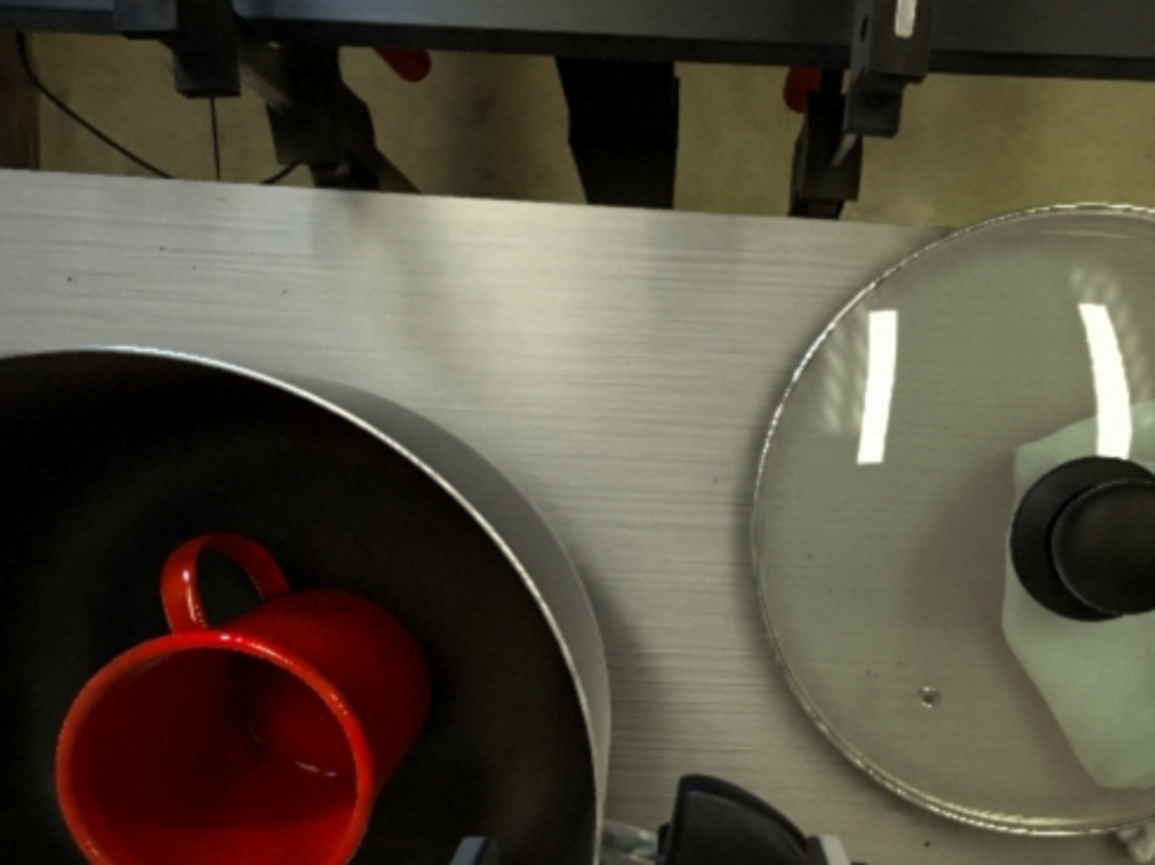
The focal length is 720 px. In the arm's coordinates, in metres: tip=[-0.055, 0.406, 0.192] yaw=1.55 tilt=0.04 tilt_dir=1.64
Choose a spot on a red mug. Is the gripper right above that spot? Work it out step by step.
Red mug: pixel (170, 769)
Going straight down, the gripper lands at: (650, 667)
Offset right in the image ≈ -0.166 m
Offset up in the image ≈ -0.016 m
Image right, in the arm's axes = (cos(yaw), sin(yaw)) = (cos(1.55), sin(1.55)) = (0.021, 1.000)
Image up, in the arm's axes = (-sin(yaw), cos(yaw)) = (-1.000, 0.021)
Move = offset right × image right + offset up × image up = -0.166 × (0.021, 1.000) + (-0.016) × (-1.000, 0.021) = (0.013, -0.166) m
Goal = tip + move = (-0.055, 0.406) + (0.013, -0.166) = (-0.042, 0.240) m
Length of the move = √(0.013² + (-0.166)²) = 0.167 m
Lined up (within 0.02 m)? 0.167 ≥ 0.02, so no
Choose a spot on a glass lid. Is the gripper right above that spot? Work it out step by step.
Glass lid: pixel (1151, 580)
Going straight down, the gripper lands at: (650, 667)
Offset right in the image ≈ 0.161 m
Offset up in the image ≈ 0.051 m
Image right, in the arm's axes = (cos(yaw), sin(yaw)) = (cos(1.55), sin(1.55)) = (0.021, 1.000)
Image up, in the arm's axes = (-sin(yaw), cos(yaw)) = (-1.000, 0.021)
Move = offset right × image right + offset up × image up = 0.161 × (0.021, 1.000) + 0.051 × (-1.000, 0.021) = (-0.048, 0.162) m
Goal = tip + move = (-0.055, 0.406) + (-0.048, 0.162) = (-0.103, 0.568) m
Length of the move = √((-0.048)² + 0.162²) = 0.169 m
Lined up (within 0.02 m)? 0.169 ≥ 0.02, so no
